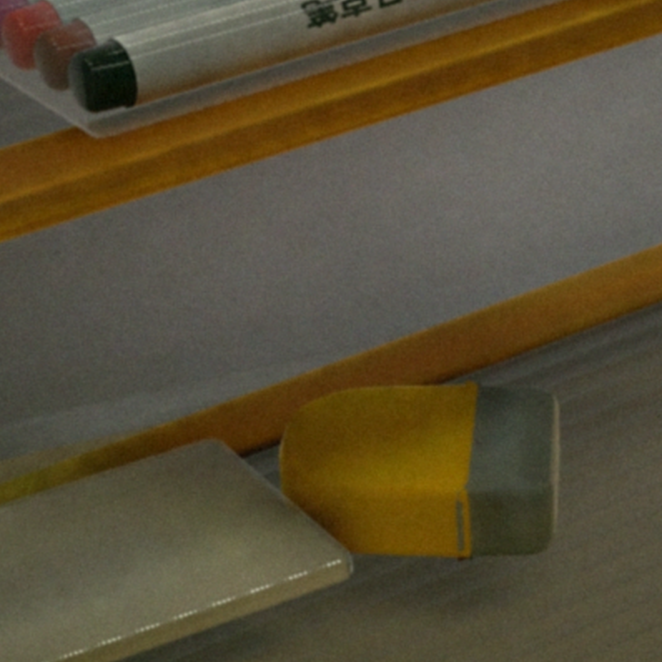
The distance between the lens and the white flat box at (x=132, y=556) is 540 mm.
Comparing how far the point at (x=559, y=50) and the point at (x=438, y=243) are from the camera, the farther is the point at (x=438, y=243).
Between the point at (x=59, y=170) and the point at (x=591, y=192), the nearer to the camera turns out to be the point at (x=59, y=170).
distance from the white flat box at (x=132, y=556) to the point at (x=273, y=212) is roughly 158 mm
The point at (x=559, y=50) lies at a distance from the point at (x=59, y=170) of about 88 mm.
